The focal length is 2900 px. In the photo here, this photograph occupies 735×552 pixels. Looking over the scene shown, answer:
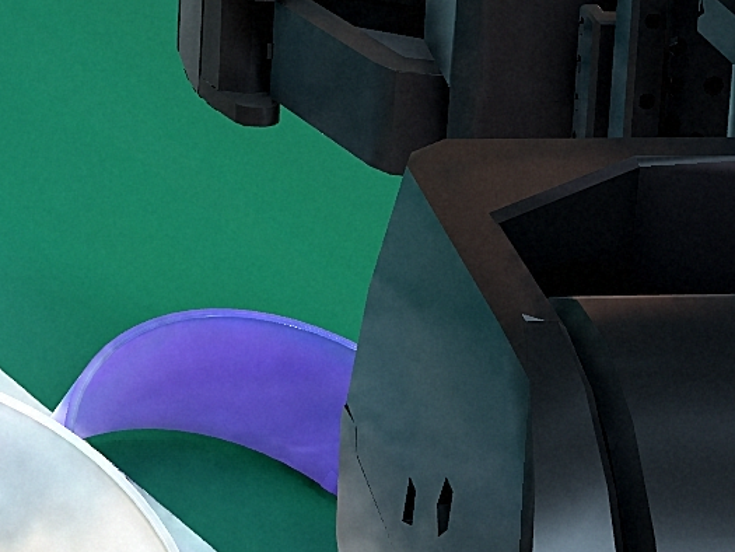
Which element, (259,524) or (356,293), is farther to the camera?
(356,293)

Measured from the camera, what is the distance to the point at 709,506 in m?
0.25

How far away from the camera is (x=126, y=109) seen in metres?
0.82

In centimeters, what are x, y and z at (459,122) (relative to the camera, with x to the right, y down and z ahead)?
(1.5, -2.4, 45.7)

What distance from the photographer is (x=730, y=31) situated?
0.36 m

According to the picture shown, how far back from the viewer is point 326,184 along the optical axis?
0.83 metres

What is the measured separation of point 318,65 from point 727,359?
0.23 meters

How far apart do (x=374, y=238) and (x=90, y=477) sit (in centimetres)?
24.8

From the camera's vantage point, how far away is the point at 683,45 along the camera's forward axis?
1.422ft

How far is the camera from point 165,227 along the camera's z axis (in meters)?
0.79

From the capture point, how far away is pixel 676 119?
438mm

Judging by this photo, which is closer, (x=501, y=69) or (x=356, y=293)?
(x=501, y=69)

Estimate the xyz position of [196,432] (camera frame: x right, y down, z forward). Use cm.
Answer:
(-4.3, 4.0, 73.9)

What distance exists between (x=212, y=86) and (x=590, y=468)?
274mm

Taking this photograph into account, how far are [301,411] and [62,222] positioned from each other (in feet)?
0.31

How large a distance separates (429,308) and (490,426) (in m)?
0.03

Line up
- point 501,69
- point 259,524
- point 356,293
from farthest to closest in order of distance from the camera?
point 356,293 > point 259,524 > point 501,69

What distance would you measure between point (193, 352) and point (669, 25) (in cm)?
30.5

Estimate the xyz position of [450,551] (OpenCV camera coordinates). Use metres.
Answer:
(0.008, 0.026, 0.271)

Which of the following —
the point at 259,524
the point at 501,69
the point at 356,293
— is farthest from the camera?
the point at 356,293

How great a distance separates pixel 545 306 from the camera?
0.905 ft

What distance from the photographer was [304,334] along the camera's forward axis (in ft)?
2.33
